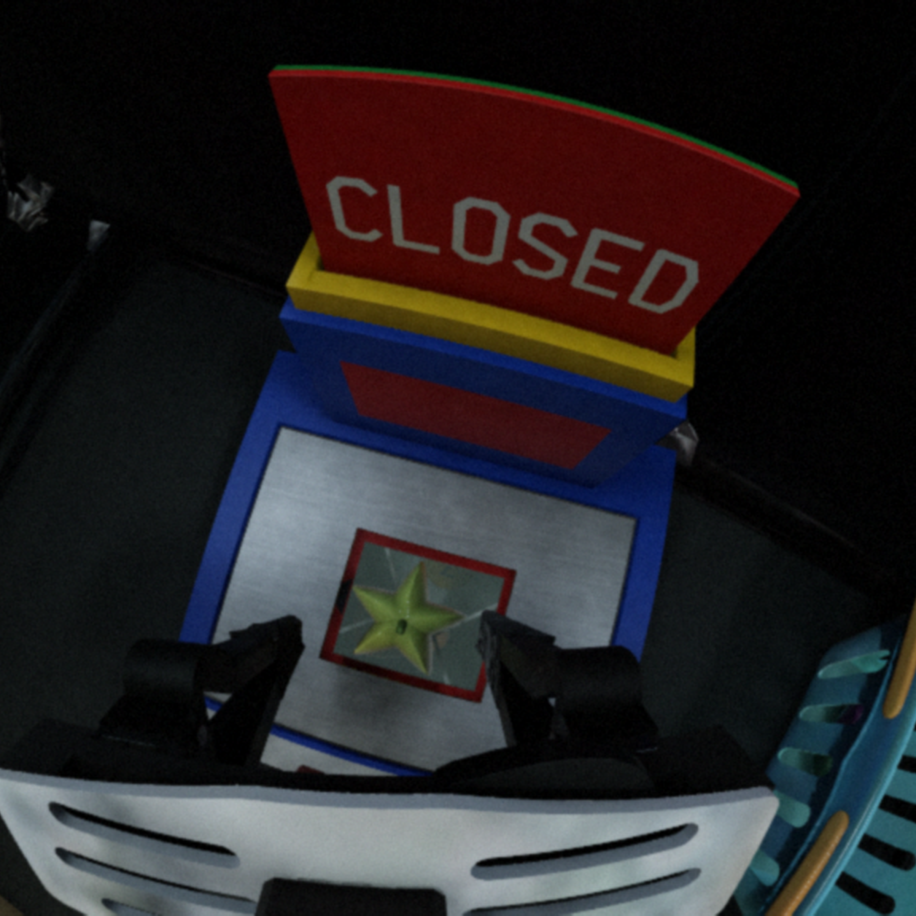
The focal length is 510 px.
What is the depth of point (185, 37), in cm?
15.4
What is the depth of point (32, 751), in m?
0.070
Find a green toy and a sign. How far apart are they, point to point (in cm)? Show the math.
Green toy: at (415, 619), depth ≈ 18.1 cm
Sign: at (551, 172), depth ≈ 8.2 cm
Offset across the image ≈ 11.6 cm
Depth offset = 18.1 − 8.2 = 9.9 cm
Distance = √(offset across the image² + depth offset²) = √(11.6² + 9.9²) = 15.3 cm
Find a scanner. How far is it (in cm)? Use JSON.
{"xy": [396, 366], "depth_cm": 15.6}
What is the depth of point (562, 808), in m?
0.058
